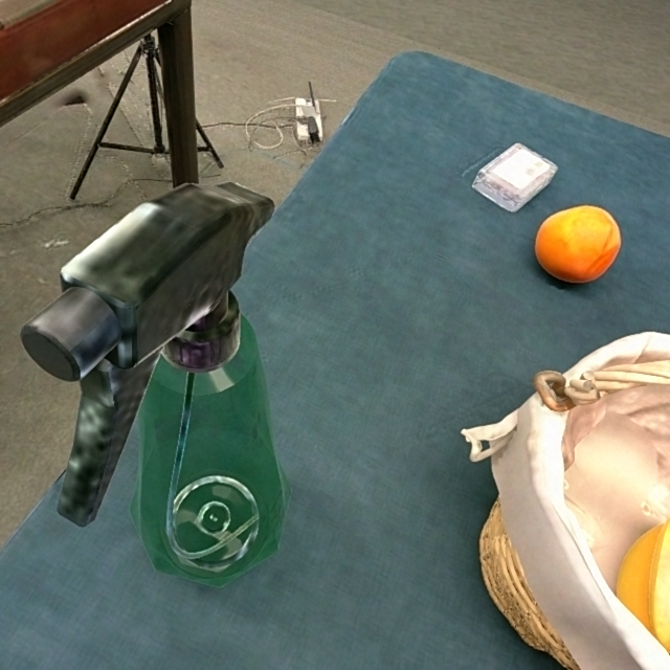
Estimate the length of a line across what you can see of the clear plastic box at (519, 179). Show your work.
Physical size ~ 6.4 cm
Edge pixels: (491, 161), (538, 192)
Apparent size = sqrt((538 - 491)**2 + (192 - 161)**2) = 56 px
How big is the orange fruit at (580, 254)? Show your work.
Physical size ~ 7.3 cm
Edge pixels: (568, 209), (588, 281)
Apparent size = sqrt((588 - 568)**2 + (281 - 209)**2) = 75 px
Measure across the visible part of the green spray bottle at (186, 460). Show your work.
Physical size ~ 6.3 cm
Edge pixels: (138, 472), (274, 440)
Apparent size = sqrt((274 - 138)**2 + (472 - 440)**2) = 140 px
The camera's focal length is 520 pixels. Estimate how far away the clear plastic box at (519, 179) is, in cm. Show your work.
Distance from the camera = focal length * physical size / apparent size = 520 * 6.4 / 56 = 59.4 cm
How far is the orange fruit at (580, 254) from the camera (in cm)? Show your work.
Distance from the camera = focal length * physical size / apparent size = 520 * 7.3 / 75 = 50.6 cm
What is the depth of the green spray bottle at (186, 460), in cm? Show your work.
Distance from the camera = focal length * physical size / apparent size = 520 * 6.3 / 140 = 23.4 cm
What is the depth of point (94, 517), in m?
0.15
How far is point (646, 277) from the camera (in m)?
0.56
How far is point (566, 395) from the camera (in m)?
0.30
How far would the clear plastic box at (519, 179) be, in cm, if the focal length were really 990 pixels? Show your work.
Distance from the camera = focal length * physical size / apparent size = 990 * 6.4 / 56 = 113.1 cm
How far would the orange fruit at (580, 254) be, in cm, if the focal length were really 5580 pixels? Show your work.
Distance from the camera = focal length * physical size / apparent size = 5580 * 7.3 / 75 = 543.1 cm
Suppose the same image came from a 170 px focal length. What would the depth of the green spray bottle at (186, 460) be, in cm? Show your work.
Distance from the camera = focal length * physical size / apparent size = 170 * 6.3 / 140 = 7.7 cm
